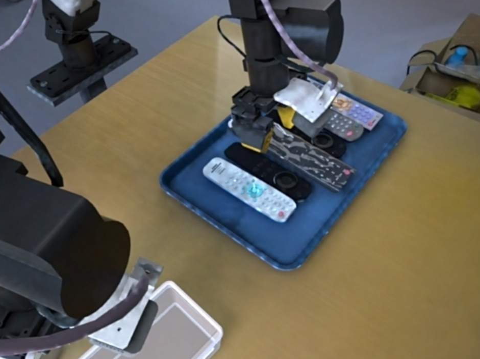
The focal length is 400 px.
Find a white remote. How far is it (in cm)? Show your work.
Pixel: (238, 179)
Edges: (207, 164), (291, 214)
Apparent size = sqrt((291 - 207)**2 + (214 - 164)**2) = 98 px
Actual size ~ 15.4 cm
Distance = focal length * actual size / apparent size = 400 * 15.4 / 98 = 62.9 cm
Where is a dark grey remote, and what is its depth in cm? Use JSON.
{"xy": [313, 162], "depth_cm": 62.5}
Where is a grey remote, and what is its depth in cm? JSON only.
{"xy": [346, 129], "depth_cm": 67.8}
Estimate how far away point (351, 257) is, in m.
0.56
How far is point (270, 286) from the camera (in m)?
0.53
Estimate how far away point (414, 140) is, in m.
0.70
